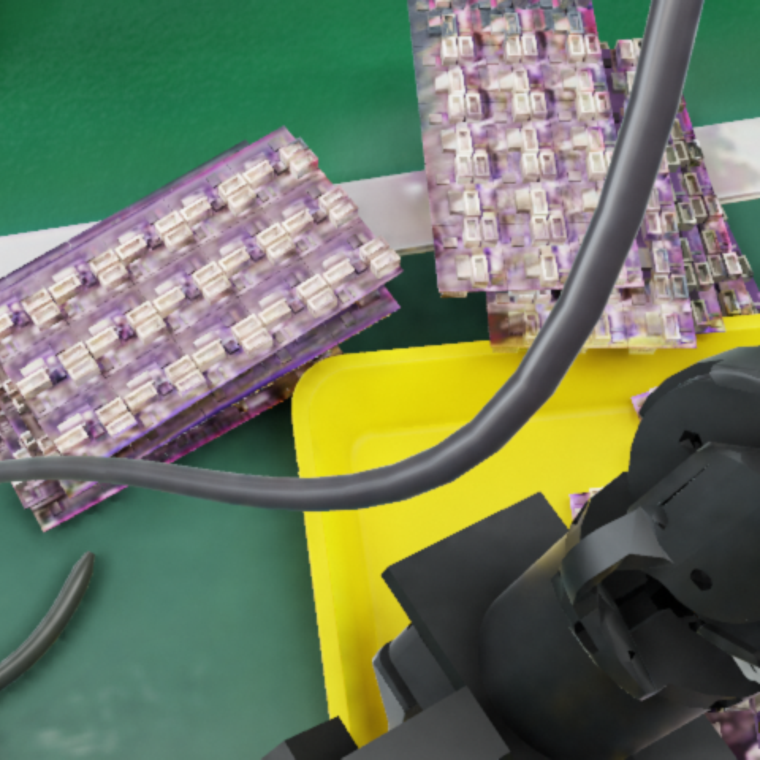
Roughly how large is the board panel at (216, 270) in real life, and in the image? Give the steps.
Actual size ≈ 14.4 cm
Endpoints: (20, 394), (345, 190)
Size in pixels = √((345 - 20)² + (394 - 190)²) = 384 px
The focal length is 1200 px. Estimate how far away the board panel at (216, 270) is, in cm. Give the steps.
Depth = focal length · actual size / size in pixels = 1200 · 14.4 / 384 = 45.0 cm
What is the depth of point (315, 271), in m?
0.449
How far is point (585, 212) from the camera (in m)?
0.469
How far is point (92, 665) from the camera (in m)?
0.460
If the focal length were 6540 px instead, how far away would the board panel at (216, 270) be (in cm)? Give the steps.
Depth = focal length · actual size / size in pixels = 6540 · 14.4 / 384 = 245.2 cm
